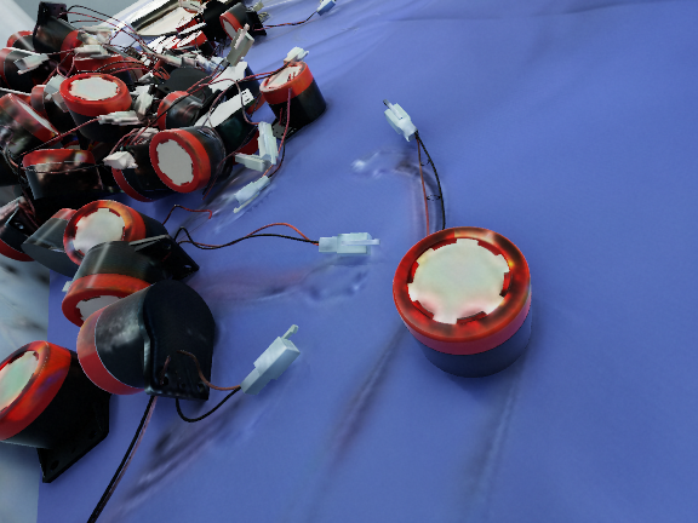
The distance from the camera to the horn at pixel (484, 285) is 12cm.
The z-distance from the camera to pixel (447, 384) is 14cm.
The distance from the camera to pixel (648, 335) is 12cm.
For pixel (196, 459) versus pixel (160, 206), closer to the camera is pixel (196, 459).
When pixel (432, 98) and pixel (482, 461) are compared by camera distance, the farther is pixel (432, 98).
